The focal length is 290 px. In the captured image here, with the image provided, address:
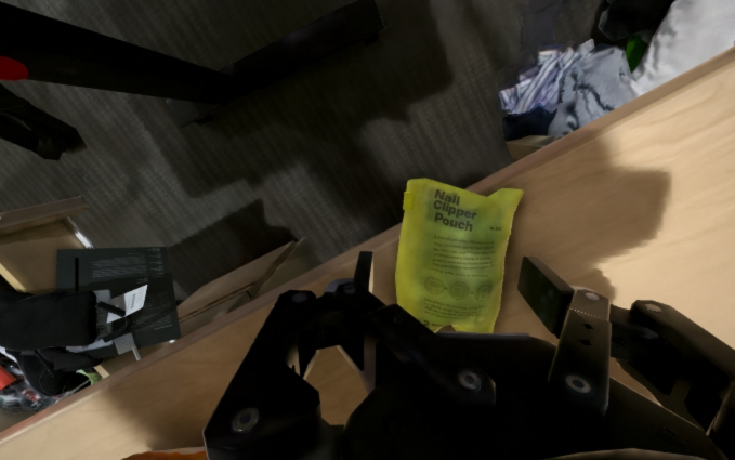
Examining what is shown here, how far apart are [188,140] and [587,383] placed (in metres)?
1.122

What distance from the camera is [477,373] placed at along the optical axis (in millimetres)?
69

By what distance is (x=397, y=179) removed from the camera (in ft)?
2.992

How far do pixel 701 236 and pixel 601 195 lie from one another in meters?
0.065

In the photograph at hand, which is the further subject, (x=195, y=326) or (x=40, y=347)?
(x=195, y=326)

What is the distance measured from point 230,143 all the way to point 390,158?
20.18 inches

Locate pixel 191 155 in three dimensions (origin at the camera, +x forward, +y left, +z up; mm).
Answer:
(962, 564, 247)

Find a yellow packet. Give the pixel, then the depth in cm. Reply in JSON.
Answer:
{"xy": [429, 288], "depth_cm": 16.2}

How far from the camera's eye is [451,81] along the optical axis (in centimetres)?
79.9

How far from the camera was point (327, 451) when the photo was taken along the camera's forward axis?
6.7 cm

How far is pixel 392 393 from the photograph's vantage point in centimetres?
7.3

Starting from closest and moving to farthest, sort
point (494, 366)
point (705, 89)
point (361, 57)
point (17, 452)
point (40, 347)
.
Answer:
point (494, 366) → point (705, 89) → point (17, 452) → point (40, 347) → point (361, 57)

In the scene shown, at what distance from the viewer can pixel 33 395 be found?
1.667 feet

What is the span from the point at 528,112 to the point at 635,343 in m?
0.772

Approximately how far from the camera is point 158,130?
3.103 ft

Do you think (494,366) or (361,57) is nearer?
(494,366)

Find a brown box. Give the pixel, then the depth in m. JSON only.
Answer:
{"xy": [251, 276], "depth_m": 0.765}

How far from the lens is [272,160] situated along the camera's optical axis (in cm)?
93.8

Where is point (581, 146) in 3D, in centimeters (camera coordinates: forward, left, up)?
(14.1, -11.3, 4.4)
